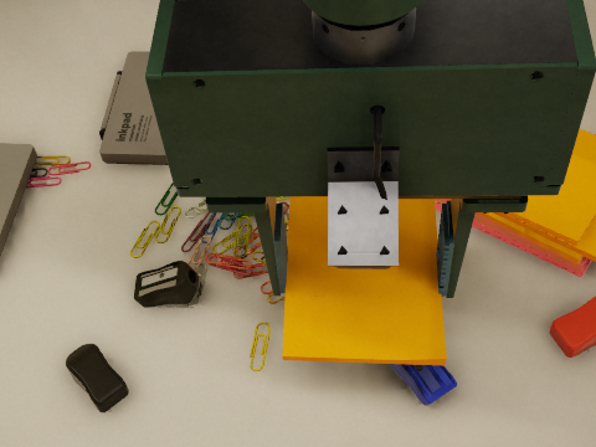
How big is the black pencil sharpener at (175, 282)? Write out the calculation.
Actual span ≈ 3.7 cm
Opposite edges: (135, 287), (198, 280)
Span in pixels = √((198 − 135)² + (287 − 280)²) = 63 px
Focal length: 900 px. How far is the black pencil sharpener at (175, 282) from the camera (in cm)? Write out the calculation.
Distance = focal length × actual span / span in pixels = 900 × 3.7 / 63 = 52.9 cm
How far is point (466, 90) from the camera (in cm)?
31.1
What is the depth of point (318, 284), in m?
0.444
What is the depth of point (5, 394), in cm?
49.1
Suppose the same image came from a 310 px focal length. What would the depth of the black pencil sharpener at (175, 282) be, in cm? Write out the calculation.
Distance = focal length × actual span / span in pixels = 310 × 3.7 / 63 = 18.2 cm
